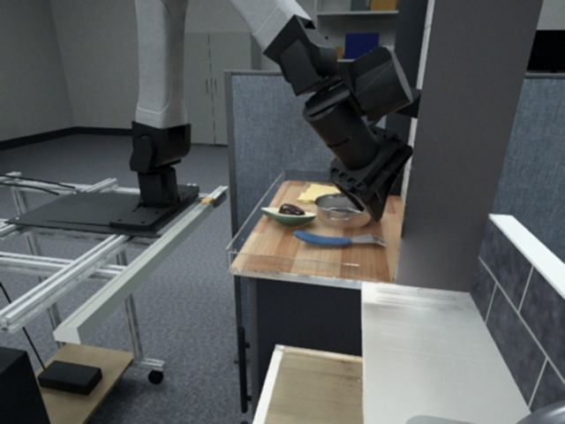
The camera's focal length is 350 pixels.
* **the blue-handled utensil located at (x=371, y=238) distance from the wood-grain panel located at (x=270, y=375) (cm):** 23
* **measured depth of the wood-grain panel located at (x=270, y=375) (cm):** 44
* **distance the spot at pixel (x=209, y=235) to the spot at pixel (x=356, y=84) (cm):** 162
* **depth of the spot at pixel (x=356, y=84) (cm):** 40
